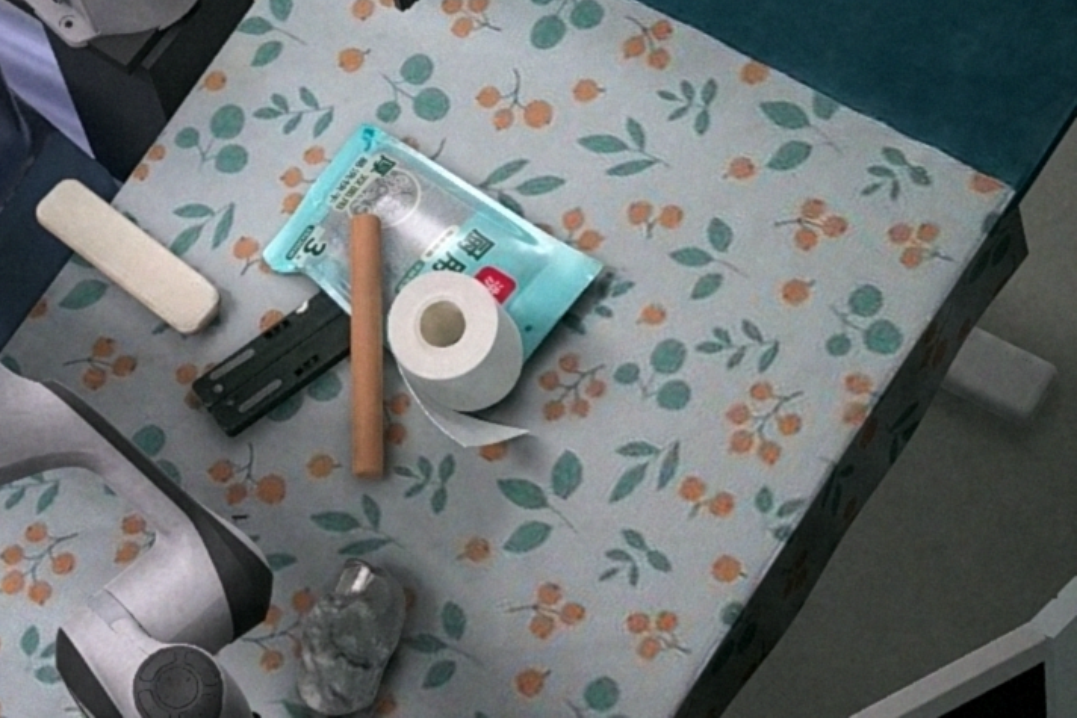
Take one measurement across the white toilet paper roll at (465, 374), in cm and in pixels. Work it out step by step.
True size: about 15.6 cm
Edge pixels: (431, 270), (489, 444)
Size in pixels = sqrt((489 - 431)^2 + (444 - 270)^2) = 183 px
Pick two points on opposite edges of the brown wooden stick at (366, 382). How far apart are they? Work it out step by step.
True size: about 24.3 cm
Edge pixels: (366, 213), (366, 478)
Size in pixels = 478 - 213 = 265 px
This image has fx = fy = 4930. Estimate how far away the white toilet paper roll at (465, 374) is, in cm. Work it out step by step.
Depth = focal length * true size / size in pixels = 4930 * 15.6 / 183 = 420.3 cm
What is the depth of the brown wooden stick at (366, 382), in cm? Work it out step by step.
Depth = focal length * true size / size in pixels = 4930 * 24.3 / 265 = 452.1 cm
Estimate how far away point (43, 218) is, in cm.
442.2
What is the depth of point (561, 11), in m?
4.471
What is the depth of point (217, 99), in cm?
448.3
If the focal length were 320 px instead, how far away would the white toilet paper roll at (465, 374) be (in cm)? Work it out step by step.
Depth = focal length * true size / size in pixels = 320 * 15.6 / 183 = 27.3 cm
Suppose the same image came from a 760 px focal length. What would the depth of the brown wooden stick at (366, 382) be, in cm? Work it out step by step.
Depth = focal length * true size / size in pixels = 760 * 24.3 / 265 = 69.7 cm
